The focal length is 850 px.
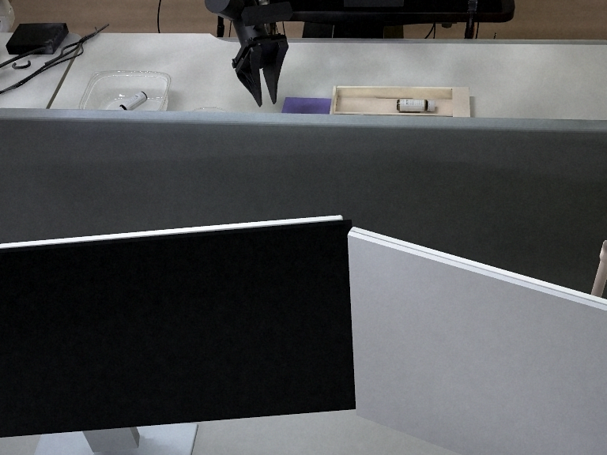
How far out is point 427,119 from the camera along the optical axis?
1.12m

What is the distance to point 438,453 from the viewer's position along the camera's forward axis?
1227 millimetres

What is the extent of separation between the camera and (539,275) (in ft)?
4.25

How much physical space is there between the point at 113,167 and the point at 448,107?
80.3 cm

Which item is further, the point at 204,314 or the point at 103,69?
the point at 103,69

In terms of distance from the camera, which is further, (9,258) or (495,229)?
(495,229)

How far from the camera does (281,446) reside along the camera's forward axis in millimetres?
1252

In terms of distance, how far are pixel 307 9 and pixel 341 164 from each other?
0.95 meters

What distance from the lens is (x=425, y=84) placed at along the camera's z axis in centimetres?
183.0

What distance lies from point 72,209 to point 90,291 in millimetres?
403

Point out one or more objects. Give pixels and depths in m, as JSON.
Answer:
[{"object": "power brick", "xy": [39, 35], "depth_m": 2.021}, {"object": "white bottle", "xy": [415, 103], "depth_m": 1.747}]

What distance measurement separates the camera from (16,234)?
4.498 feet

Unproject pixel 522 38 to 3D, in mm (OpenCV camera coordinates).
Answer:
(815, -706, 3157)

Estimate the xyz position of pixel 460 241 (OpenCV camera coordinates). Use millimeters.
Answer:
(234, 21, 1262)

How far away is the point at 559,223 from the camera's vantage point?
121.3 centimetres

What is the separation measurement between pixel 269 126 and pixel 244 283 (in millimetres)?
282

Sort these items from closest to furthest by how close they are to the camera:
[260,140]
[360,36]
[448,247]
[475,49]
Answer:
[260,140], [448,247], [475,49], [360,36]

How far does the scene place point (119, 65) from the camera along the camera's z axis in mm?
1963
